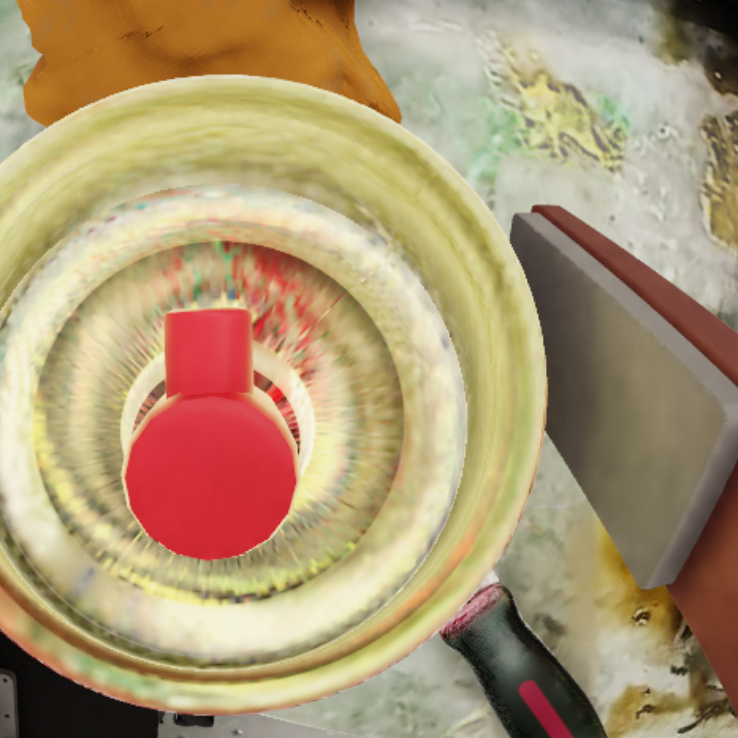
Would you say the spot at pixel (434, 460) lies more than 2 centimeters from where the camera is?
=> Yes.
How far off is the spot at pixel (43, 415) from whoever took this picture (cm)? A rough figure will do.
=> 4 centimeters.
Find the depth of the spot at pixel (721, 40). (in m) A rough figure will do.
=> 0.24 meters.
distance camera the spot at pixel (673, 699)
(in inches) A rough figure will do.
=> 10 inches.
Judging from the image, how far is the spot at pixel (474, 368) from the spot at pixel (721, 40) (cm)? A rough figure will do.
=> 28 centimeters.
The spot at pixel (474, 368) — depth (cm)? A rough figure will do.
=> 5 centimeters.
